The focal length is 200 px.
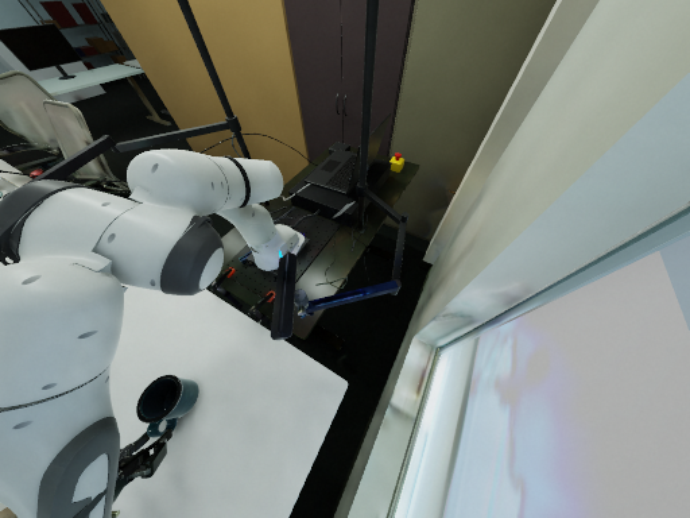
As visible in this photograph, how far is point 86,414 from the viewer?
0.22 metres

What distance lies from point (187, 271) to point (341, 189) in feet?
2.67

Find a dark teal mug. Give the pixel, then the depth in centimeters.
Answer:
[166, 395], 59.1 centimeters

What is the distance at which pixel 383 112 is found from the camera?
1380 millimetres

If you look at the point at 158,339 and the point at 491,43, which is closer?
the point at 158,339

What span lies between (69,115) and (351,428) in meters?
2.60

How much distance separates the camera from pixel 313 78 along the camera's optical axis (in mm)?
1443

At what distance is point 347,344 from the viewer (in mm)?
1472

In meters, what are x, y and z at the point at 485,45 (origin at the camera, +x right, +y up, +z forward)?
(0.662, 1.004, 0.950)

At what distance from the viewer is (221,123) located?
736 mm

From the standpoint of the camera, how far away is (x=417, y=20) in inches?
39.49

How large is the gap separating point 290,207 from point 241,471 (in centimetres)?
95.8

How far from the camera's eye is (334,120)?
1588mm

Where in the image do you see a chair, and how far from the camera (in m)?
(76,123), 1.277 m

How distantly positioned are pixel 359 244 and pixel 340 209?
7.11 inches

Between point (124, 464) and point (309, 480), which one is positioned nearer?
point (124, 464)

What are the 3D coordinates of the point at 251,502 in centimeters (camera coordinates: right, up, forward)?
(-22.3, -57.9, 48.1)

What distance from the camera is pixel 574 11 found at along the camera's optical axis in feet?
2.02

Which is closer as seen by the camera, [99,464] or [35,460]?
[35,460]
